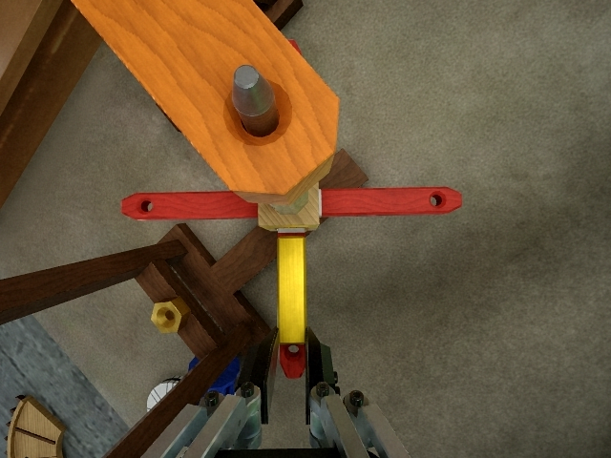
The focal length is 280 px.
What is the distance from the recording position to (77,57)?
0.983 ft

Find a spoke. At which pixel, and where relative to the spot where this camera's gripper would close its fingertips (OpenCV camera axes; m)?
(337, 201), offset (0.029, -0.082, 0.008)

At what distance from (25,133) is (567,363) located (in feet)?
1.944

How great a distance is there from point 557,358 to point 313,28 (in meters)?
0.366

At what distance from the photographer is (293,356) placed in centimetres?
18.4

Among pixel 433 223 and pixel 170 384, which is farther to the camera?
pixel 170 384

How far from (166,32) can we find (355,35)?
24.3 cm

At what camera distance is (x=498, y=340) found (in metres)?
0.255

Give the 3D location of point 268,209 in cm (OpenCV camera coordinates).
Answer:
(-2.0, -1.1, 15.6)

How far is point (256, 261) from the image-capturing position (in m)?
0.279

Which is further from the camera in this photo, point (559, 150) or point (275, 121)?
point (559, 150)

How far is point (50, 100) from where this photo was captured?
311 mm

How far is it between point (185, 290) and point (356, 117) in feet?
0.719

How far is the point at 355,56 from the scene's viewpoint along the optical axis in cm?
25.4

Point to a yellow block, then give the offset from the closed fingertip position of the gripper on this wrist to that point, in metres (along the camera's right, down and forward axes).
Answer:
(289,335), offset (-0.001, 0.000, -0.010)

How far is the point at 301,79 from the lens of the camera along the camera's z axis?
0.196 ft

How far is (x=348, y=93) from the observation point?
0.258 m

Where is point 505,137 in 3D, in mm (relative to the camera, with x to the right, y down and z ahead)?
(168, -76, 236)

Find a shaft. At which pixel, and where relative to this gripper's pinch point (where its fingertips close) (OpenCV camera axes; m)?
[247,79], offset (-0.002, -0.089, -0.132)

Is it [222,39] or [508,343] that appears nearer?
[222,39]
